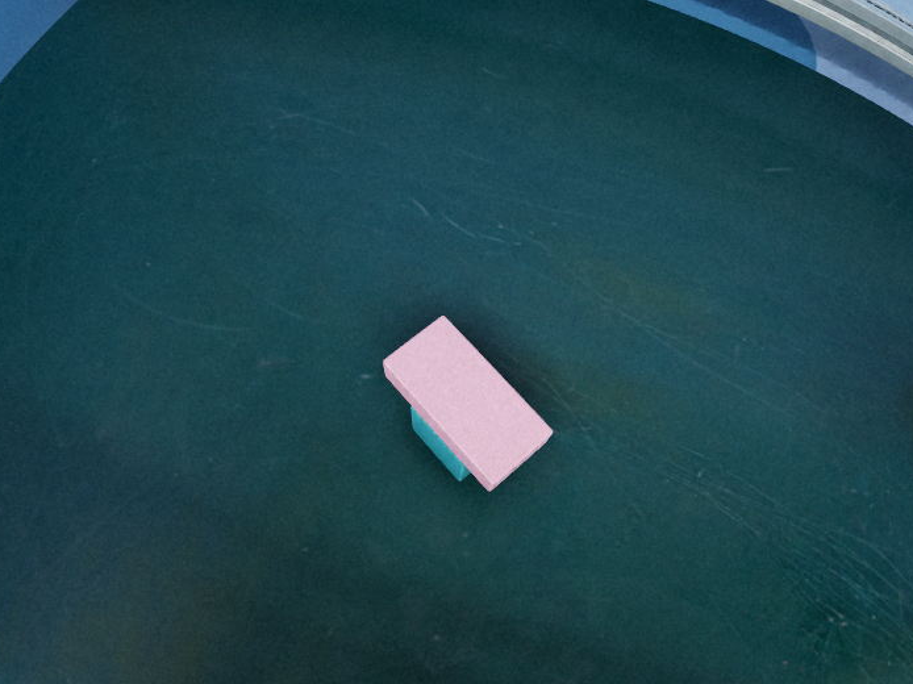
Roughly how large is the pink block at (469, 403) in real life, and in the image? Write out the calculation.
True size ~ 5.8 cm
Endpoints: (411, 339), (522, 462)
Size in the image = sqrt((522 - 411)**2 + (462 - 339)**2) = 166 px
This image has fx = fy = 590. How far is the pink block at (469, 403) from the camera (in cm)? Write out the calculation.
Distance from the camera = focal length * true size / size in the image = 590 * 5.8 / 166 = 20.6 cm
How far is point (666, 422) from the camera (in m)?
0.25
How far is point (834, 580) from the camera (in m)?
0.23
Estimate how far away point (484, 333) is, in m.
0.26
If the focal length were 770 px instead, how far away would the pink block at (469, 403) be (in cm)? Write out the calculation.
Distance from the camera = focal length * true size / size in the image = 770 * 5.8 / 166 = 26.9 cm
